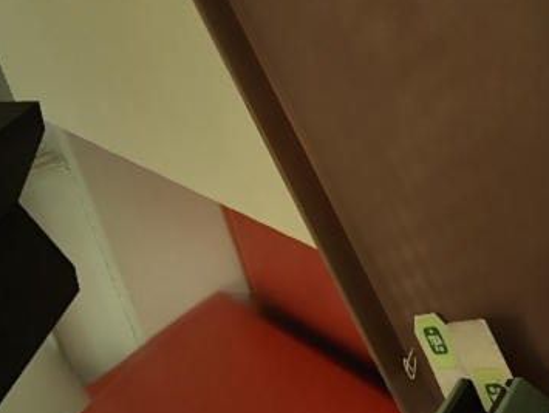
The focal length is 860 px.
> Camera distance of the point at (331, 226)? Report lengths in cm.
53.2 cm.
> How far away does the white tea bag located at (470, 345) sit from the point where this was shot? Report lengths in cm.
41.8 cm.
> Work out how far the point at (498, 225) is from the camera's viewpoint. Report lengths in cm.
39.4 cm.
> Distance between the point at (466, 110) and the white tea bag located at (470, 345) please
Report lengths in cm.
11.8 cm.
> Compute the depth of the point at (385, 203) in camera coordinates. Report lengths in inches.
18.9 in.
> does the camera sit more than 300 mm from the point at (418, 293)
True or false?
True.
